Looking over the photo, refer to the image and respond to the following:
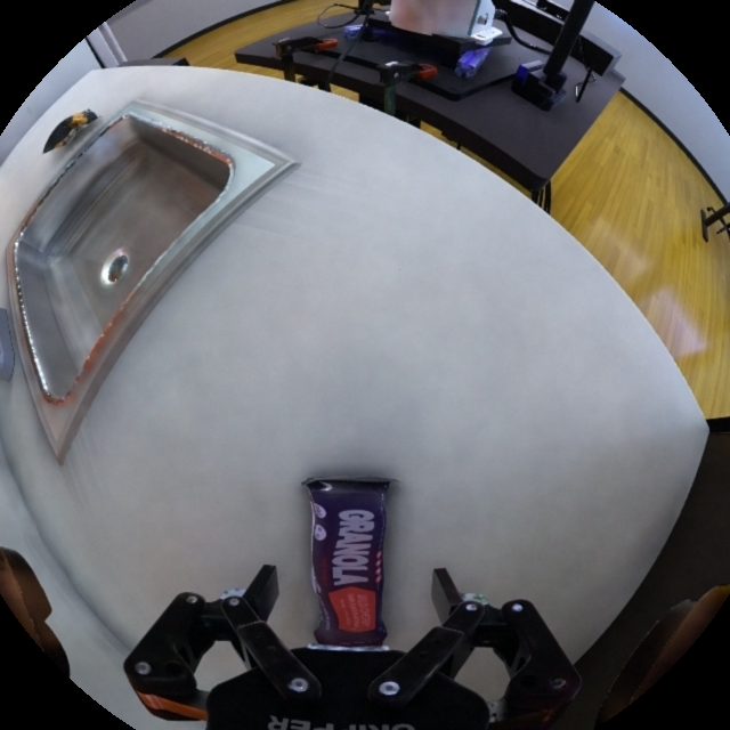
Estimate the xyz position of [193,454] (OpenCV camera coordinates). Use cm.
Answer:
(-11.6, 6.1, 17.2)

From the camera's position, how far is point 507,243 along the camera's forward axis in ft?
0.658

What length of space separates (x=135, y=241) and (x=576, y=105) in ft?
2.538

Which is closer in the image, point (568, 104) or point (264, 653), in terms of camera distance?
point (264, 653)

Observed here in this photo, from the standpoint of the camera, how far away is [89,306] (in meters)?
0.306

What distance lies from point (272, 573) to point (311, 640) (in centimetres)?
9.7

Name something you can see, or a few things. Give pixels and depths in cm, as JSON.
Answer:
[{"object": "purple snack bar", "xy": [353, 600], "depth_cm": 14.5}]

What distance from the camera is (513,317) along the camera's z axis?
0.623 feet

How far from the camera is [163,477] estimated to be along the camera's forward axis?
0.169 meters

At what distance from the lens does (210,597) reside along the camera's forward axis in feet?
0.502

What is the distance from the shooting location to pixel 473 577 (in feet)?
0.522

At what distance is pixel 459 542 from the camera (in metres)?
0.164

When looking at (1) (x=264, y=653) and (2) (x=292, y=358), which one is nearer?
(1) (x=264, y=653)

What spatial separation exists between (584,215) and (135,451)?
2.001 m

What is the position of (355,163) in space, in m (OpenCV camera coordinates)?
(-0.008, -0.171, 0.212)

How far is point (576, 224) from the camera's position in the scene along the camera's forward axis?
120.4 centimetres

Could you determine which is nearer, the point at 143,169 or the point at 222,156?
the point at 222,156

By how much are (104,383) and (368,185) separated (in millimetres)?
272
